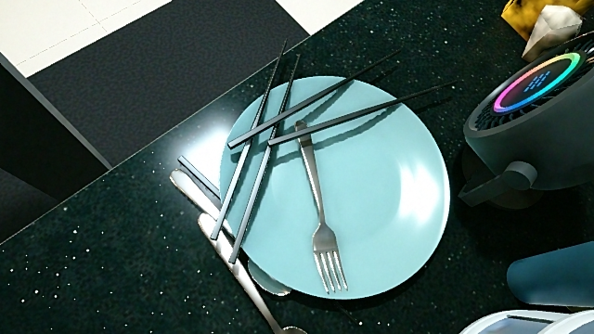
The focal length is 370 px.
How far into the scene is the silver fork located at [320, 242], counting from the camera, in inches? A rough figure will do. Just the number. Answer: 14
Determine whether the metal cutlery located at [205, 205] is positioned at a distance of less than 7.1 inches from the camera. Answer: no
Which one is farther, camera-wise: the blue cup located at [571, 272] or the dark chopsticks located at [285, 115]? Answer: dark chopsticks
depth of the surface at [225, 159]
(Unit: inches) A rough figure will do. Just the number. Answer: 15
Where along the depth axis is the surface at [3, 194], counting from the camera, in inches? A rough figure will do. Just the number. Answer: 46
